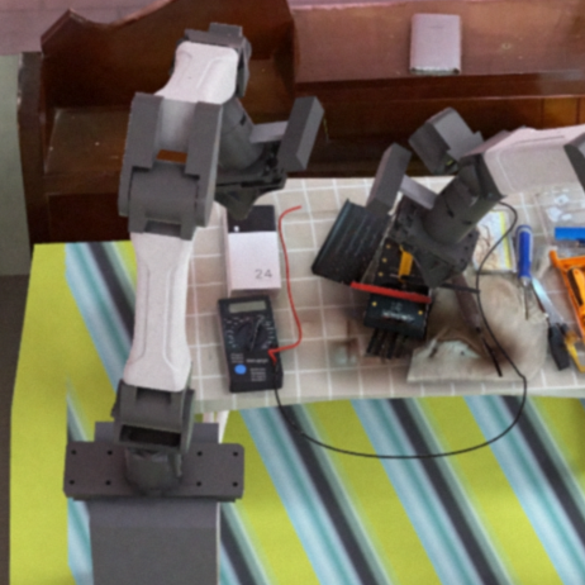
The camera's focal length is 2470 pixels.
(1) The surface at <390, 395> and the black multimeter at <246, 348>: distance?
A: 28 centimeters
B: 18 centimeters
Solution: B: 18 centimeters
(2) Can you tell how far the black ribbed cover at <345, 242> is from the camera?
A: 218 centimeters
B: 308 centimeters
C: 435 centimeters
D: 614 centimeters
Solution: B: 308 centimeters
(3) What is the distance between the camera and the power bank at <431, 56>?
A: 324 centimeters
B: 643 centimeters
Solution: A: 324 centimeters
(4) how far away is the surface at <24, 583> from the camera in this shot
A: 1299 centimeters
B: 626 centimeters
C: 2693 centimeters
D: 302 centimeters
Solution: D: 302 centimeters
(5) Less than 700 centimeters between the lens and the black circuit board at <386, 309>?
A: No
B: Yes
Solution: B: Yes
